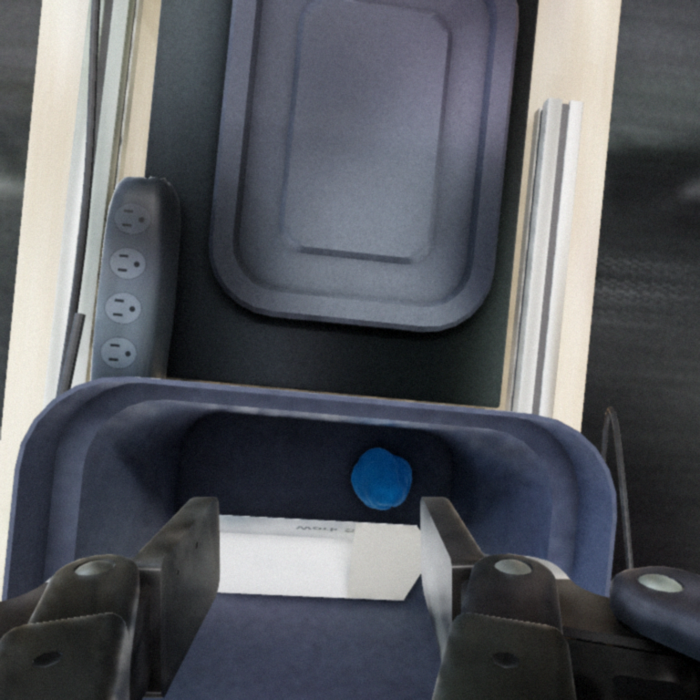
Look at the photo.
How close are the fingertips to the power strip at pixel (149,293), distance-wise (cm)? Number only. 40.3
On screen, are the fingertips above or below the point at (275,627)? above
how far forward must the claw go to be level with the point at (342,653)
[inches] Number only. 13.8
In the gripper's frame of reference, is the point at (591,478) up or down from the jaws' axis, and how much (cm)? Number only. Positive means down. 4.9
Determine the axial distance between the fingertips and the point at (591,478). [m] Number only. 0.239
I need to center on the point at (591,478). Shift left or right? right
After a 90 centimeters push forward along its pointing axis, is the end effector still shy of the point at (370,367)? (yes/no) no
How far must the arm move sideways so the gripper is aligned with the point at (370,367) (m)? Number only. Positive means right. 0.028
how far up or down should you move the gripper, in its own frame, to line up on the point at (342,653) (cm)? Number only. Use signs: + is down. 23.8
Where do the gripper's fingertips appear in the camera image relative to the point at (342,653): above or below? above
